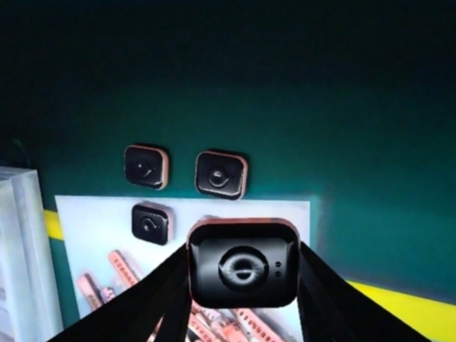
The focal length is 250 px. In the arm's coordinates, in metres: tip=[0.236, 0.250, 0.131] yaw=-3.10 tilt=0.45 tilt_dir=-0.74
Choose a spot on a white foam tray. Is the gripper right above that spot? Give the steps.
White foam tray: at (39, 296)
Spot straight below the gripper: (287, 199)
Error right in the picture: about -0.294 m
Error up in the picture: about -0.138 m
Picture right, in the arm's axes = (cos(yaw), sin(yaw)) = (cos(-3.10), sin(-3.10)) = (-0.999, -0.042)
Picture up, in the arm's axes = (-sin(yaw), cos(yaw)) = (0.042, -0.999)
Move = error right * picture right + error up * picture up = -0.294 * (-0.999, -0.042) + (-0.138) * (0.042, -0.999) = (0.288, 0.150) m
Goal = tip + move = (0.236, 0.250) + (0.288, 0.150) = (0.524, 0.400) m
Distance to move = sqrt(0.288^2 + 0.150^2) = 0.325 m
Lined up (within 0.02 m)? 0.325 >= 0.02, so no
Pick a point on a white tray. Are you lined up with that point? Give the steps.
White tray: at (34, 213)
Spot straight below the gripper: (287, 199)
Error right in the picture: about -0.289 m
Error up in the picture: about -0.036 m
Picture right, in the arm's axes = (cos(yaw), sin(yaw)) = (cos(-3.10), sin(-3.10)) = (-0.999, -0.042)
Picture up, in the arm's axes = (-sin(yaw), cos(yaw)) = (0.042, -0.999)
Move = error right * picture right + error up * picture up = -0.289 * (-0.999, -0.042) + (-0.036) * (0.042, -0.999) = (0.287, 0.048) m
Goal = tip + move = (0.236, 0.250) + (0.287, 0.048) = (0.523, 0.298) m
Distance to move = sqrt(0.287^2 + 0.048^2) = 0.291 m
Lined up (within 0.02 m)? 0.291 >= 0.02, so no
